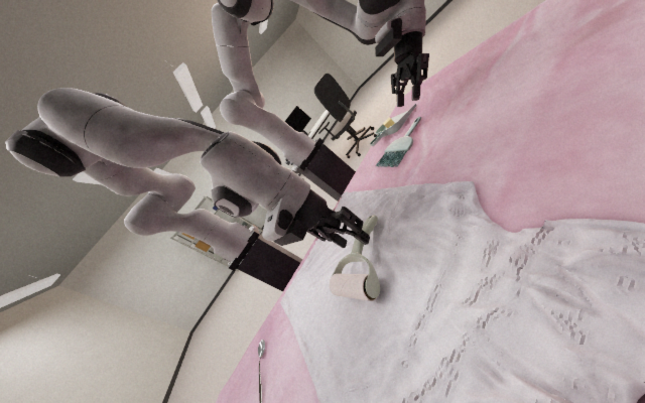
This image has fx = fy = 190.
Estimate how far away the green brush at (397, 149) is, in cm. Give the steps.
Actual size ~ 19.1 cm
Endpoints: (385, 167), (420, 117)
Apparent size = sqrt((420 - 385)**2 + (167 - 117)**2) = 61 px
Depth = focal length * actual size / apparent size = 190 * 19.1 / 61 = 59.5 cm
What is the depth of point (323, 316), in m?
0.431
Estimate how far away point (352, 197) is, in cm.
65.8
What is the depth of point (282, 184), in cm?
32.3
